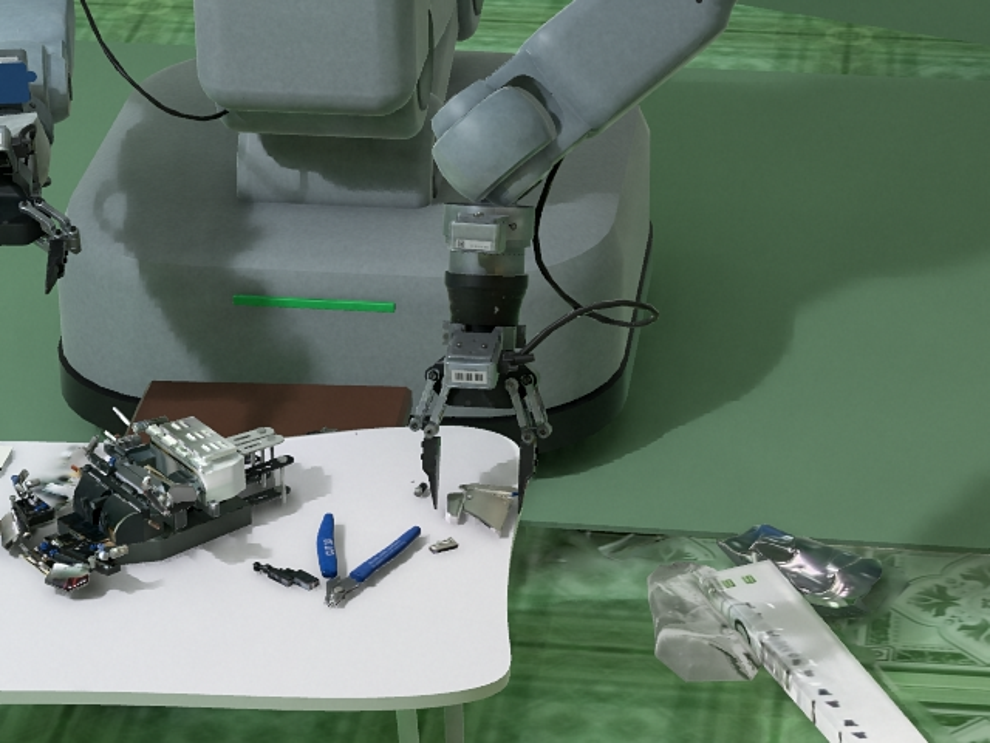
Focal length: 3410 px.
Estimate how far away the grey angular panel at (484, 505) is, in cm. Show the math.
Actual size ≈ 5.5 cm
Opposite edges: (447, 497), (508, 511)
Apparent size = √((508 - 447)² + (511 - 497)²) = 63 px
Depth = focal length × actual size / apparent size = 3410 × 5.5 / 63 = 297.7 cm
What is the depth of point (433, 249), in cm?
331.9
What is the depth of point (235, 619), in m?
2.675
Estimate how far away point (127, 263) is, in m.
3.348
